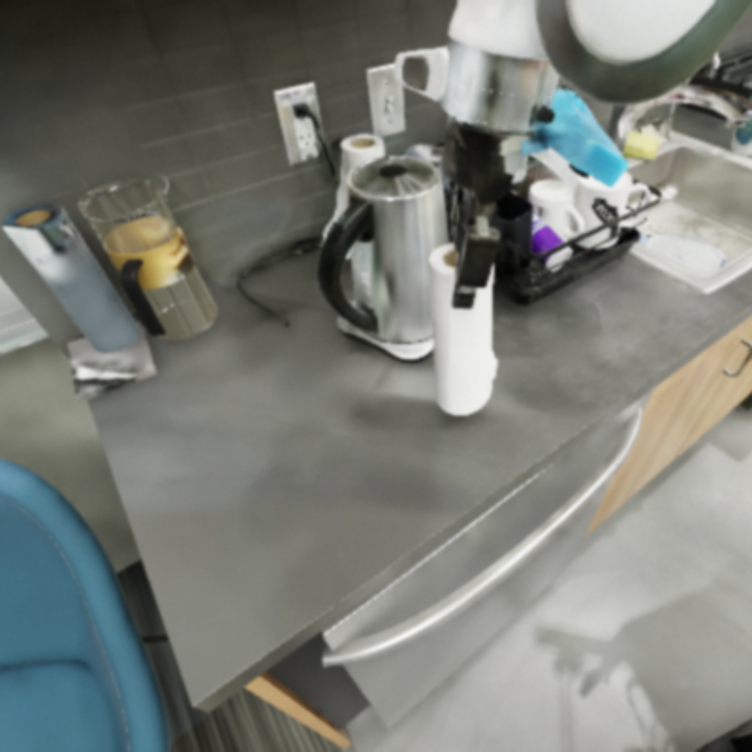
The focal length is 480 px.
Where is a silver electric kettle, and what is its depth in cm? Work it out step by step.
Pixel: (403, 243)
Endpoints: (368, 334), (400, 156)
Size in the image = √((400 - 368)² + (334 - 156)²) = 181 px
Actual size ≈ 23.9 cm
Depth = focal length × actual size / size in the image = 480 × 23.9 / 181 = 63.4 cm
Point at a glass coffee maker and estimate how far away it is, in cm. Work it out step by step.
Pixel: (149, 249)
Endpoints: (120, 276), (185, 239)
Size in the image = √((185 - 120)² + (276 - 239)²) = 75 px
Actual size ≈ 10.4 cm
Depth = focal length × actual size / size in the image = 480 × 10.4 / 75 = 66.6 cm
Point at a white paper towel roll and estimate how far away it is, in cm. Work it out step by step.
Pixel: (457, 341)
Endpoints: (432, 329), (490, 328)
Size in the image = √((490 - 432)² + (329 - 328)²) = 58 px
Actual size ≈ 6.4 cm
Depth = focal length × actual size / size in the image = 480 × 6.4 / 58 = 53.0 cm
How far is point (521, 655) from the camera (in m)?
1.21
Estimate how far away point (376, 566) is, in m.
0.51
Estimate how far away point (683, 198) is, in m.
1.28
